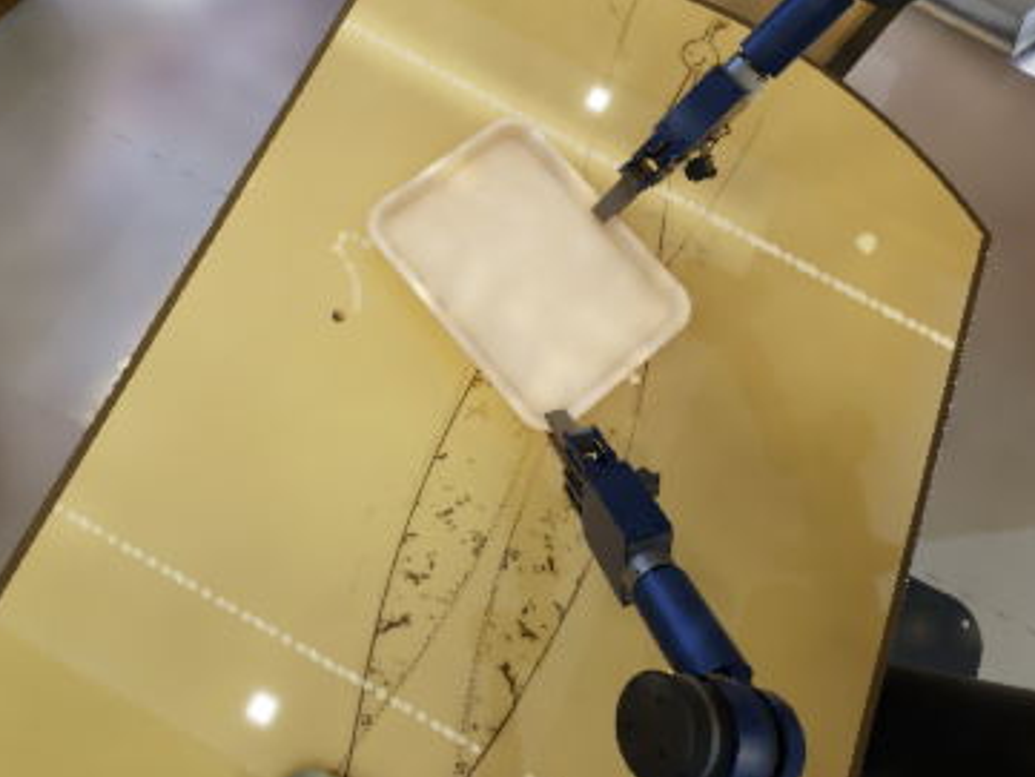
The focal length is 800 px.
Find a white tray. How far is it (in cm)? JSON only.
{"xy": [583, 305], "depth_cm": 85.5}
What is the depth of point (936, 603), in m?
1.260
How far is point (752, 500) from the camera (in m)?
0.864
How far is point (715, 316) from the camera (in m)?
0.920
